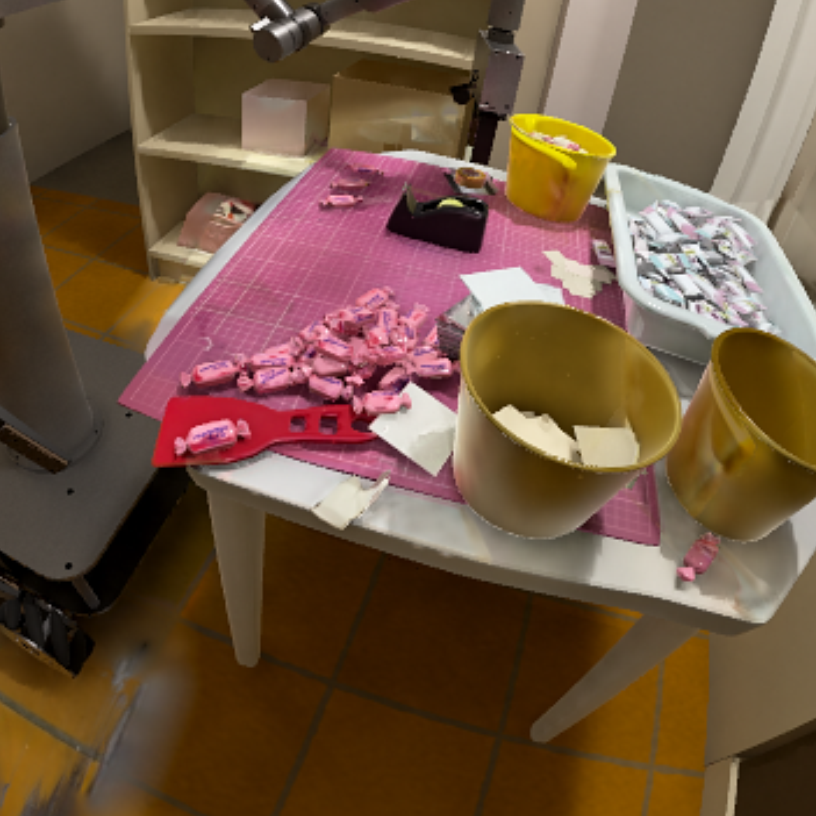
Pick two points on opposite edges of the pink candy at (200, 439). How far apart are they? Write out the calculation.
Physical size ≈ 5.8 cm
Edges: (174, 446), (248, 428)
Apparent size = √((248 − 174)² + (446 − 428)²) = 76 px
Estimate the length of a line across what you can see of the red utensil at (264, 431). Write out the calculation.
Physical size ≈ 15.9 cm
Edges: (158, 431), (357, 431)
Apparent size = 357 − 158 = 199 px
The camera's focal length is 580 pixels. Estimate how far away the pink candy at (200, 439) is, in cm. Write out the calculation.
Distance from the camera = focal length × physical size ÷ apparent size = 580 × 5.8 ÷ 76 = 44.3 cm
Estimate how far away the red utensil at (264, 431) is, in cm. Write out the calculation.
Distance from the camera = focal length × physical size ÷ apparent size = 580 × 15.9 ÷ 199 = 46.3 cm
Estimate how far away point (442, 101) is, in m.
1.21
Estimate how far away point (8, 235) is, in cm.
62.2
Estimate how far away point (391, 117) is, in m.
1.28
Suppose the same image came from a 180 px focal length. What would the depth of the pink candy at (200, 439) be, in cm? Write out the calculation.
Distance from the camera = focal length × physical size ÷ apparent size = 180 × 5.8 ÷ 76 = 13.7 cm
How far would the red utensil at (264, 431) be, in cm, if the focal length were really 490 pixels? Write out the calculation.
Distance from the camera = focal length × physical size ÷ apparent size = 490 × 15.9 ÷ 199 = 39.2 cm
